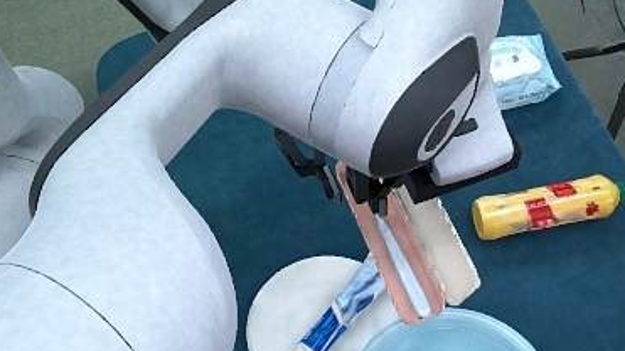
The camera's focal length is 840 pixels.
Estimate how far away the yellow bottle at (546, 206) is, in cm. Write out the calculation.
Physical size ≈ 21.0 cm
Edges: (473, 220), (619, 193)
Apparent size = sqrt((619 - 473)^2 + (220 - 193)^2) = 148 px
Distance from the camera = focal length * physical size / apparent size = 840 * 21.0 / 148 = 119.2 cm
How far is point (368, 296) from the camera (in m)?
1.120
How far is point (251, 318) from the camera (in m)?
1.115
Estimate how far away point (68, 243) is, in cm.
35.6
